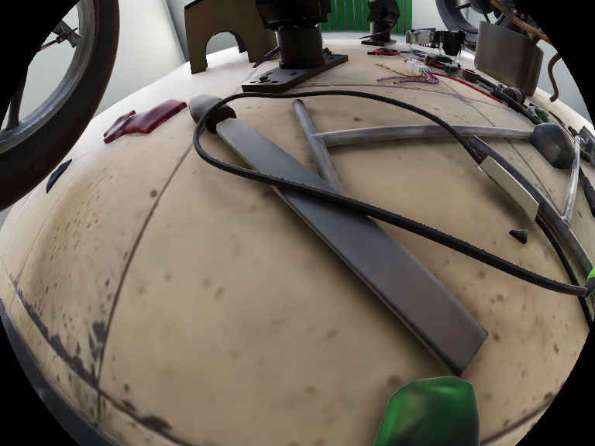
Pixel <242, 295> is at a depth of 8.1 cm.
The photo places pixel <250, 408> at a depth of 5.4 cm.
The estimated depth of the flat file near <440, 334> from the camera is 5.0 cm.
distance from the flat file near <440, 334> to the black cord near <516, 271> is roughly 3.9 cm
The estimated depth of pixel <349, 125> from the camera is 14.5 cm.
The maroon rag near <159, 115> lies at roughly 22.1 cm from the camera.
